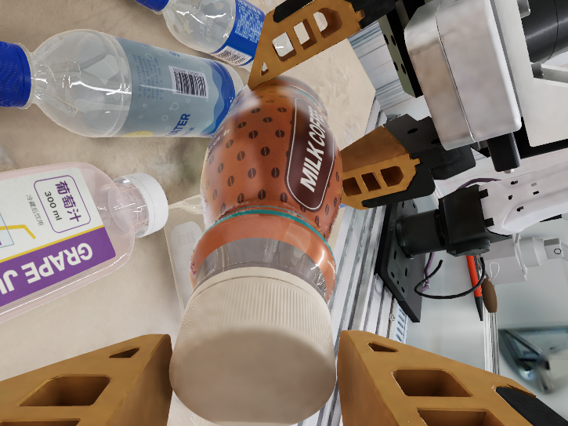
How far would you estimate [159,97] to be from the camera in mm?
249

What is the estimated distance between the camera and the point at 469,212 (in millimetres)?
512

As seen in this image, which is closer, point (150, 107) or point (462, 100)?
point (462, 100)

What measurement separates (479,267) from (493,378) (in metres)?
1.114

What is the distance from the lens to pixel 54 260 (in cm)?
19.3

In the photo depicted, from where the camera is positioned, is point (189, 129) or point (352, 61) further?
point (352, 61)

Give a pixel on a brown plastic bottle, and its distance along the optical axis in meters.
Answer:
[248,220], 0.100 meters

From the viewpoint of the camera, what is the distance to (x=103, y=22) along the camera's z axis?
0.975ft

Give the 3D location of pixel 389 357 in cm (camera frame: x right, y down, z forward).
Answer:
(2.0, 2.8, 7.5)

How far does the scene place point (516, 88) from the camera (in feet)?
0.393

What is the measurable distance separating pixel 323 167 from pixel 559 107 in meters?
0.074

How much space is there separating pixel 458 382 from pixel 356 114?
1.972ft

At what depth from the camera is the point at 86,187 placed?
0.698 ft

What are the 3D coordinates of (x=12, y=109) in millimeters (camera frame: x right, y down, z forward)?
(-159, -61, 233)

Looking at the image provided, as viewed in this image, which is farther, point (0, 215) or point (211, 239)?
point (0, 215)

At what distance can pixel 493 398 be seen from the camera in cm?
6.1

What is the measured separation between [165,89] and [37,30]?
92mm

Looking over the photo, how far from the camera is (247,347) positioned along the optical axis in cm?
7.6
